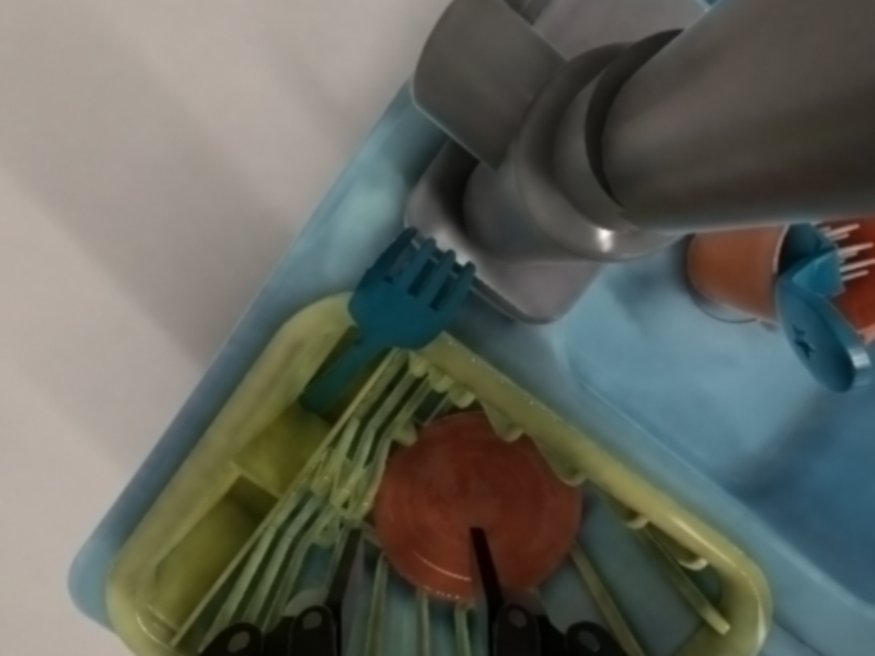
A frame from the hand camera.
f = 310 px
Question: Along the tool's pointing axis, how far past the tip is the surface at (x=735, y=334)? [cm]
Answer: 1.2 cm.

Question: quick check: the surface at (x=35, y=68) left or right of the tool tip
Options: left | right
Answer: left

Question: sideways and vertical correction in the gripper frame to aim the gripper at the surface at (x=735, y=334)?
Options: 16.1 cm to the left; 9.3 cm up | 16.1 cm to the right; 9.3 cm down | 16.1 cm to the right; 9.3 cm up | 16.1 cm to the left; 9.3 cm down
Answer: 16.1 cm to the right; 9.3 cm up

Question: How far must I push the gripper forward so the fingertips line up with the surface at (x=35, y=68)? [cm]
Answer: 2.0 cm.

